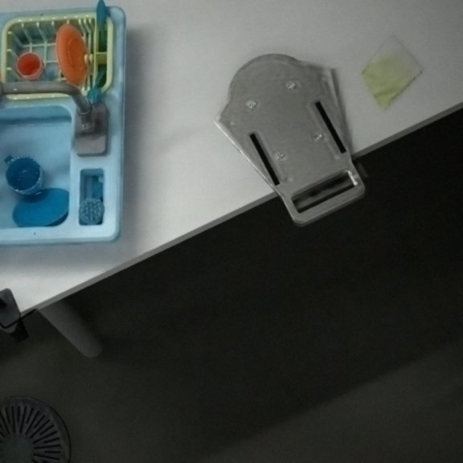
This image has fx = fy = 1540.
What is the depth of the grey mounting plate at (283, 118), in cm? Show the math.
Physical span ~ 28.6 cm
Edges: (254, 57), (329, 213)
Apparent span = sqrt((329 - 254)**2 + (213 - 57)**2) = 173 px
Distance from the camera = focal length * physical span / apparent span = 1540 * 28.6 / 173 = 254.6 cm
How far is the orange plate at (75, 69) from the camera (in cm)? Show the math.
Physical span ~ 9.9 cm
Edges: (66, 24), (78, 85)
Apparent span = sqrt((78 - 66)**2 + (85 - 24)**2) = 62 px
Distance from the camera = focal length * physical span / apparent span = 1540 * 9.9 / 62 = 245.9 cm
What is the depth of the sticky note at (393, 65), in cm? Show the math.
Physical span ~ 8.3 cm
Edges: (370, 89), (407, 52)
Apparent span = sqrt((407 - 370)**2 + (89 - 52)**2) = 52 px
Distance from the camera = focal length * physical span / apparent span = 1540 * 8.3 / 52 = 245.8 cm
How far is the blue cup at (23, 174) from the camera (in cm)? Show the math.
Physical span ~ 6.2 cm
Edges: (23, 156), (23, 193)
Apparent span = 193 - 156 = 37 px
Distance from the camera = focal length * physical span / apparent span = 1540 * 6.2 / 37 = 258.1 cm
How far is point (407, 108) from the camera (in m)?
2.392
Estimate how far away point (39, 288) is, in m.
2.448
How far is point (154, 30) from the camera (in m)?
2.528
